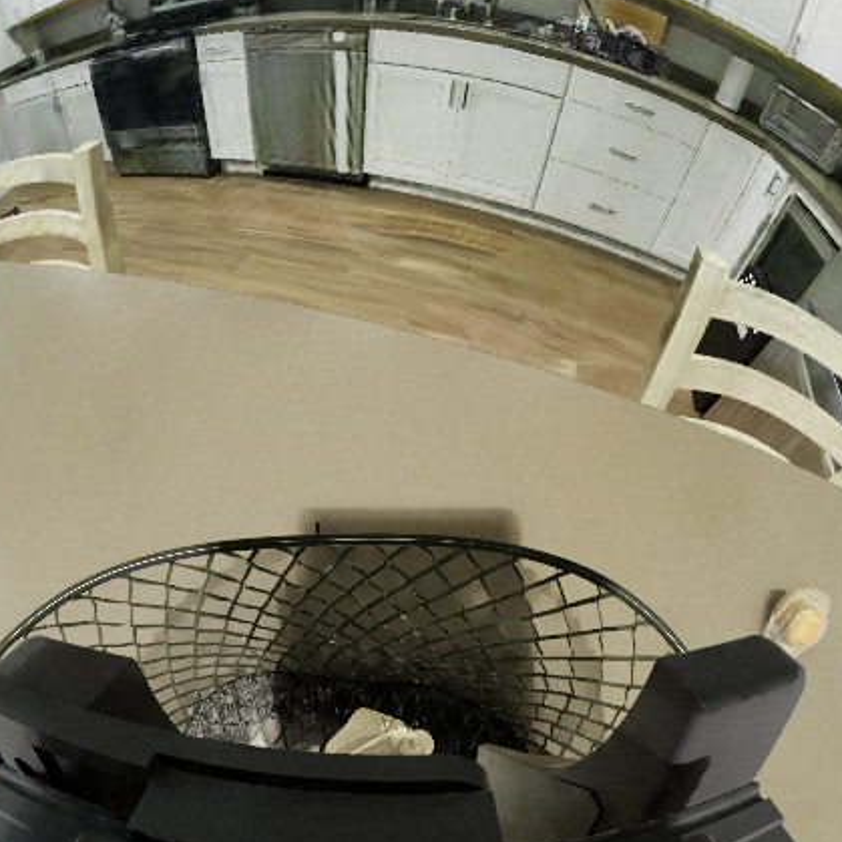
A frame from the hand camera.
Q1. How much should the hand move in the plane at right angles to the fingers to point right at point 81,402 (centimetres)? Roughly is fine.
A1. left 20 / up 11

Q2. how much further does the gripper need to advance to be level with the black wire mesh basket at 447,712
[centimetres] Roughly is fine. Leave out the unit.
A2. 4

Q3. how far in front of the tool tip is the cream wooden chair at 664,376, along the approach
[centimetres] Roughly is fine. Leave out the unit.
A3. 31

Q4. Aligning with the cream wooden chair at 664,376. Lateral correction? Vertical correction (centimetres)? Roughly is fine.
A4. right 28 / up 12

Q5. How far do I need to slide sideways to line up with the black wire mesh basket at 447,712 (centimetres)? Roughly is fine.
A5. right 2

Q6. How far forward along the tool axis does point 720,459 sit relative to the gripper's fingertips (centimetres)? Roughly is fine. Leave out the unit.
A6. 14

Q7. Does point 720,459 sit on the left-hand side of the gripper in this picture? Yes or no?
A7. no

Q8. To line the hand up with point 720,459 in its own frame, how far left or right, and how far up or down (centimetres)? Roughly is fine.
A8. right 22 / up 7

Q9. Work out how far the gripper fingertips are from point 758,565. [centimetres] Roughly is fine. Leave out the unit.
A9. 24

